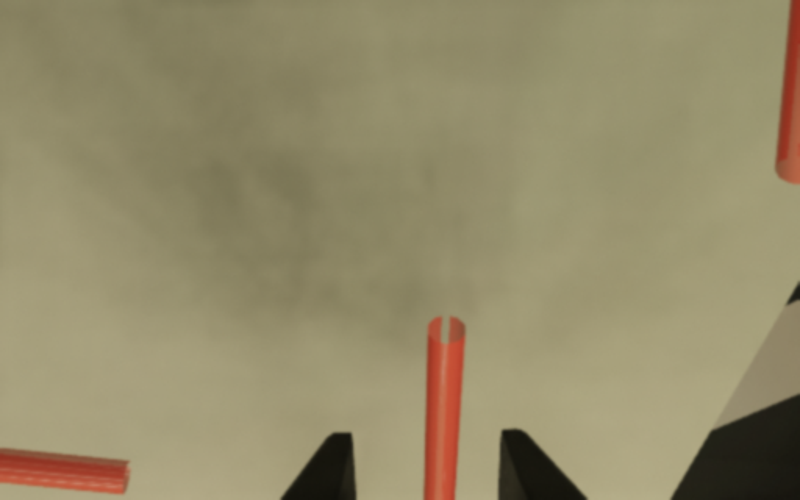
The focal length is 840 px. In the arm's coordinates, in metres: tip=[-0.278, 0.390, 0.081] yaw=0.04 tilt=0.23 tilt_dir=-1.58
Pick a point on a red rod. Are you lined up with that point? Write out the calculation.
Red rod: at (71, 477)
Spot straight below the gripper: (424, 377)
Offset right in the image ≈ -0.059 m
Offset up in the image ≈ -0.019 m
Image right, in the arm's axes = (cos(yaw), sin(yaw)) = (cos(0.04), sin(0.04)) = (0.999, 0.040)
Image up, in the arm's axes = (-sin(yaw), cos(yaw)) = (-0.040, 0.999)
Move = offset right · image right + offset up · image up = -0.059 · (0.999, 0.040) + (-0.019) · (-0.040, 0.999) = (-0.058, -0.021) m
Target = tip + move = (-0.278, 0.390) + (-0.058, -0.021) = (-0.336, 0.369) m
Distance to move = √((-0.058)² + (-0.021)²) = 0.062 m
Lined up (within 0.02 m)? 0.062 ≥ 0.02, so no
